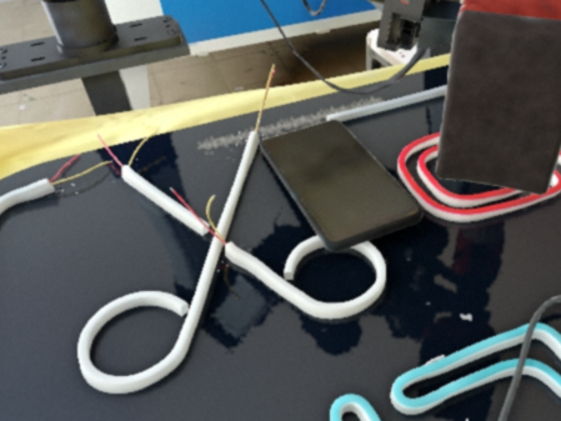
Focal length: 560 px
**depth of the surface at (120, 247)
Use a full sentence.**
Relative to the camera, the surface at (120, 247) sits at a depth of 44.2 centimetres.

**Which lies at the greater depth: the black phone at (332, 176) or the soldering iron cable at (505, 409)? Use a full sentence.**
Between the black phone at (332, 176) and the soldering iron cable at (505, 409), the more distant from the lens is the black phone.

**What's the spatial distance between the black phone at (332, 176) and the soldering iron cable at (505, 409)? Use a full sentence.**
Measured point to point, the black phone at (332, 176) and the soldering iron cable at (505, 409) are 22.6 centimetres apart.

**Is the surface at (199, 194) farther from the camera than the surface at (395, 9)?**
Yes.

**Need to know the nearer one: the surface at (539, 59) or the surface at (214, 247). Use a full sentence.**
Between the surface at (539, 59) and the surface at (214, 247), the one more in the foreground is the surface at (539, 59).

